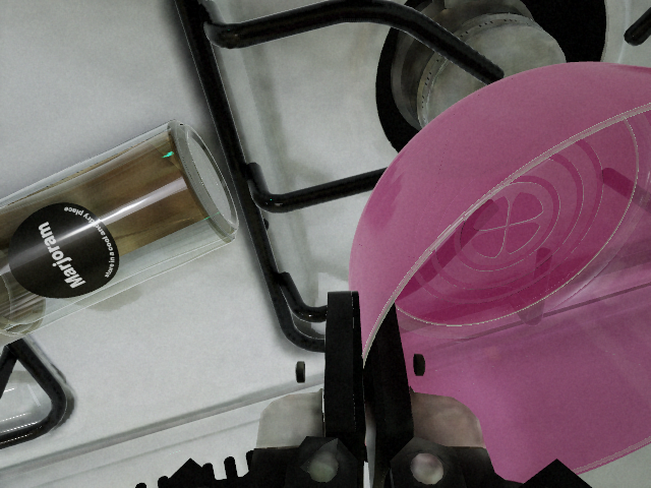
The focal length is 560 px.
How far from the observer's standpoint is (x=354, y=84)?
0.222 metres

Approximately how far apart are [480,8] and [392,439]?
0.184m

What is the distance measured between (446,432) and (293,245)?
0.561 ft

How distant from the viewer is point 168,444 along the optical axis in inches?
11.03

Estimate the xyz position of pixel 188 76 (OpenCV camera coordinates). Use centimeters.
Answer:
(-4.5, -5.5, 18.3)

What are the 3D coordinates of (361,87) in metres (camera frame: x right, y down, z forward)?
(0.014, -0.062, 0.222)

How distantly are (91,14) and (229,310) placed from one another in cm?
13.1

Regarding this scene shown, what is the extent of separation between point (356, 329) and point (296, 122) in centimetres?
13.5

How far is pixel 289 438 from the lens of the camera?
96 millimetres

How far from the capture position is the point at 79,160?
0.191 meters

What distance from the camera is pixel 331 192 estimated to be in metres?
0.188

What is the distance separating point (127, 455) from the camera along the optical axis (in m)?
0.279

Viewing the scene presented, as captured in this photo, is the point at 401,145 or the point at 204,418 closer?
the point at 204,418

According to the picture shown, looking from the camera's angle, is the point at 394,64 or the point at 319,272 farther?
the point at 319,272

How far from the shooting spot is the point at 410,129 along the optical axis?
1.005 feet

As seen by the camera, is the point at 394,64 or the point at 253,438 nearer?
the point at 394,64

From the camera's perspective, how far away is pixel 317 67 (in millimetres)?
216
